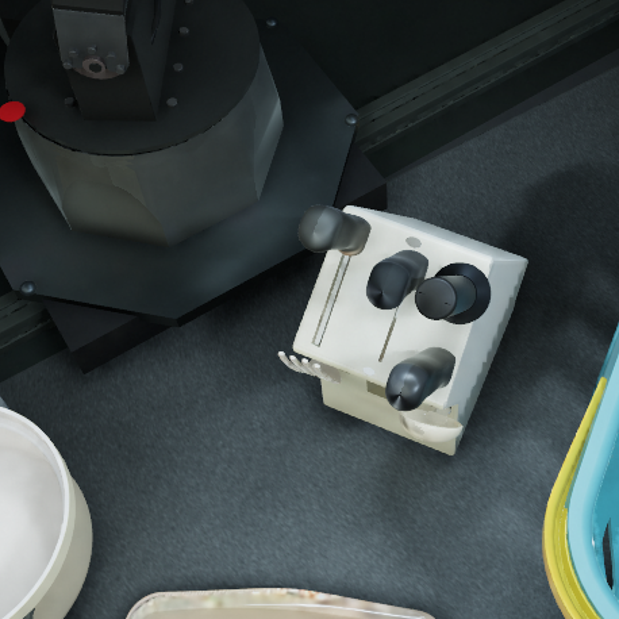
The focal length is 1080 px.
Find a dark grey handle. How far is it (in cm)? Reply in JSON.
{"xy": [326, 225], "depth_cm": 39.1}
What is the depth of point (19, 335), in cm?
56.2
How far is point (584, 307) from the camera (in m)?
0.584
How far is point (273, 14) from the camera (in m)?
0.700
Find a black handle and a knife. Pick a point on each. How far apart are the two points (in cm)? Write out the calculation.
Black handle: at (464, 298), depth ~ 40.0 cm
Knife: at (400, 266), depth ~ 39.1 cm
Offset across the image ~ 2.6 cm
Depth offset = 40.0 - 39.1 = 0.9 cm
Total distance = sqrt(offset across the image**2 + depth offset**2) = sqrt(2.6**2 + 0.9**2) = 2.8 cm
